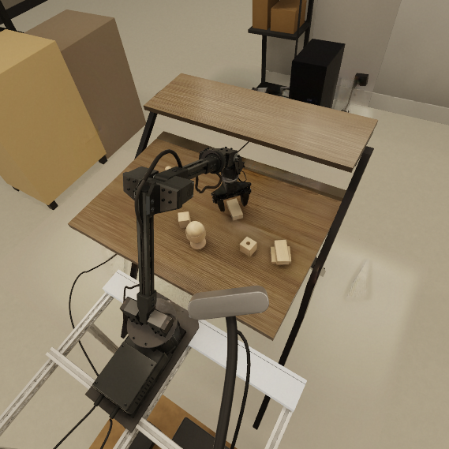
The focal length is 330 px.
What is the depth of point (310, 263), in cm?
77.6
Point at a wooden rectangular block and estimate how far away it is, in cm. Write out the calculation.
Location: (280, 244)
Edges: (280, 239), (283, 264)
Size in the image = sqrt((283 - 280)^2 + (264 - 239)^2) = 25 px
Actual size ≈ 6.2 cm
Depth = focal length * actual size / size in the image = 330 * 6.2 / 25 = 81.8 cm
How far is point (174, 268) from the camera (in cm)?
80.6
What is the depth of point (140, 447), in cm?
102.8
